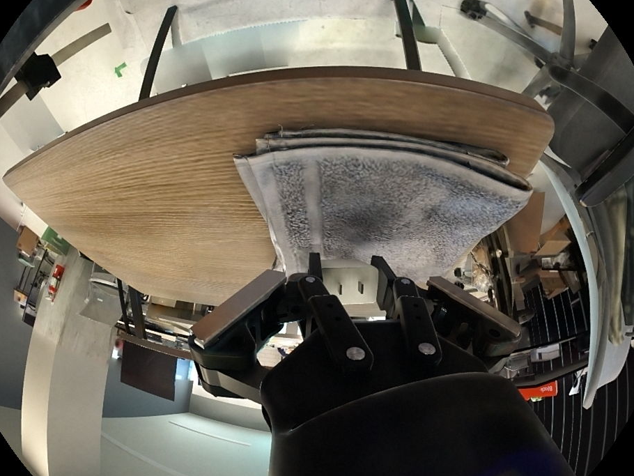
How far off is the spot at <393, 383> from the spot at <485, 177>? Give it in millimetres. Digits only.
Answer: 108
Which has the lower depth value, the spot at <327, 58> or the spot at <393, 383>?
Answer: spot at <393, 383>
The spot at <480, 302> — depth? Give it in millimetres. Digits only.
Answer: 101
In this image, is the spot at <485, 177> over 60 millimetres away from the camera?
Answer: yes
